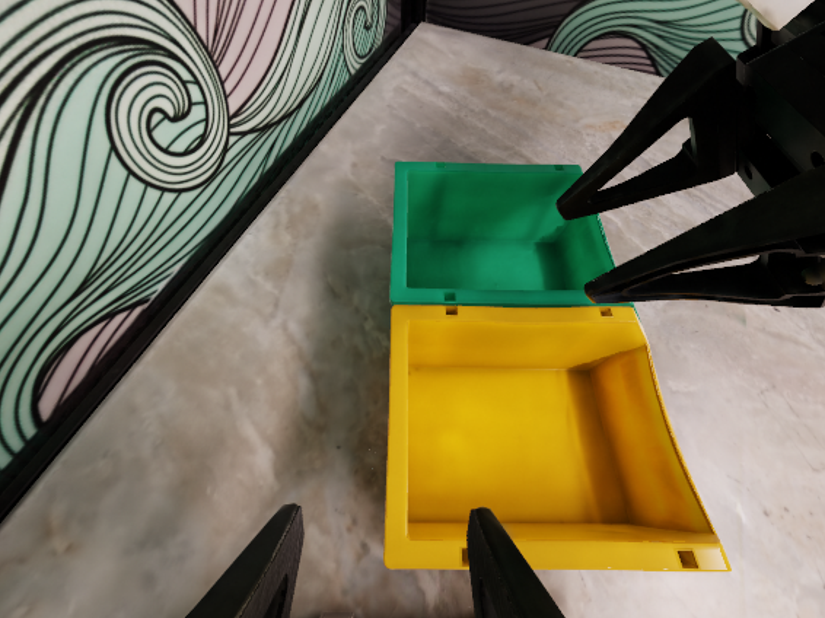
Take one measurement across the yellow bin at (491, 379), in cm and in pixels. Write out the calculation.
True span ≈ 12.1 cm
Opposite edges: (557, 569), (559, 307)
Span in pixels = √((559 − 557)² + (569 − 307)²) = 262 px
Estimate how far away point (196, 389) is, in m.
0.244
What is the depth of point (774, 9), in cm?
7.1
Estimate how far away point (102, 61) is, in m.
0.217
